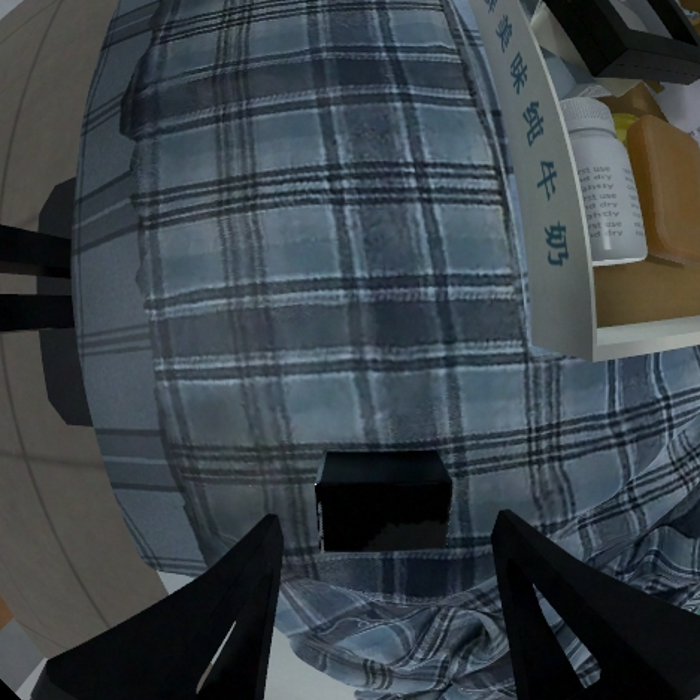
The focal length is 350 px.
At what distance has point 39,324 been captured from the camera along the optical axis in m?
0.374

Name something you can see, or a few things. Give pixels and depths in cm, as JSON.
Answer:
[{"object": "small black block", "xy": [387, 508], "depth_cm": 10.2}]

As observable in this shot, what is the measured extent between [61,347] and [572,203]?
3.100ft

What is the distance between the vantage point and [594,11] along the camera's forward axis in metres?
0.049

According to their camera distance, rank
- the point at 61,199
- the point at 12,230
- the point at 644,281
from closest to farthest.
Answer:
the point at 644,281 < the point at 12,230 < the point at 61,199

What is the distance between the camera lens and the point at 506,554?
8.0cm

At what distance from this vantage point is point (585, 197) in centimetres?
8.5

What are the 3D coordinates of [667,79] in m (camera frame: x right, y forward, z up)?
(0.122, 0.063, 0.103)

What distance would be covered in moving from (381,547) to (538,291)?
0.340ft

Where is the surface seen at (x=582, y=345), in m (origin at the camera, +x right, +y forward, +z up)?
(0.067, 0.085, 0.000)

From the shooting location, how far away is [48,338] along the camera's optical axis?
0.642 m

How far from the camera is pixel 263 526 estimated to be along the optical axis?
0.084 m

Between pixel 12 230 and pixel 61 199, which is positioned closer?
pixel 12 230

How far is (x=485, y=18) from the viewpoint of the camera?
92 mm

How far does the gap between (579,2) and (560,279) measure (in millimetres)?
97

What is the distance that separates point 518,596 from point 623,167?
5.27 inches

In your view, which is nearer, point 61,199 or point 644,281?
point 644,281

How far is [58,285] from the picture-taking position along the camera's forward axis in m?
0.626
